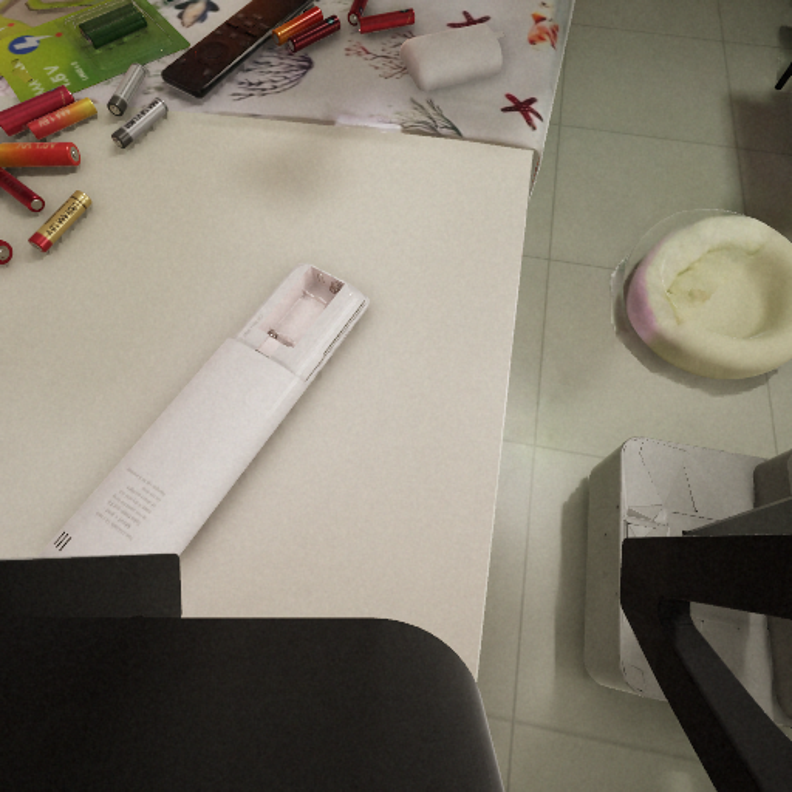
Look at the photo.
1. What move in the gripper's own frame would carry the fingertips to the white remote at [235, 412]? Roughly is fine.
Left 7 centimetres, then up 2 centimetres, then forward 13 centimetres
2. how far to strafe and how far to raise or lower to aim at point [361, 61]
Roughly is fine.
Left 3 centimetres, then up 26 centimetres
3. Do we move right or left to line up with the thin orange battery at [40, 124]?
Left
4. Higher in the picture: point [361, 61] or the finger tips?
Point [361, 61]
